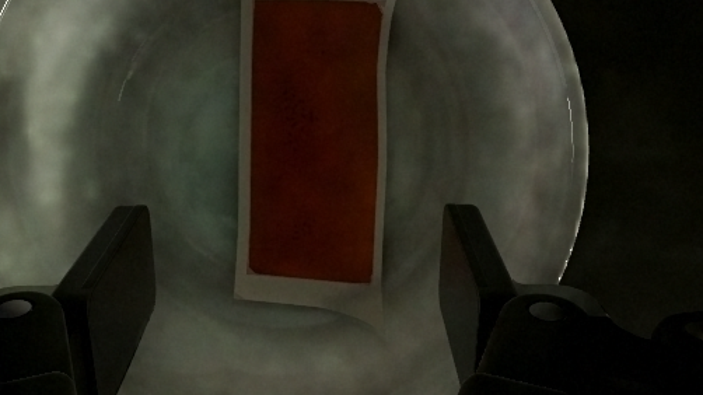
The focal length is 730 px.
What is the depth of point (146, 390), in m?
0.15
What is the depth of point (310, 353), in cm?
17.6
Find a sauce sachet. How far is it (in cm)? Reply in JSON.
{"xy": [283, 123], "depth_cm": 17.3}
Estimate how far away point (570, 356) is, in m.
0.09
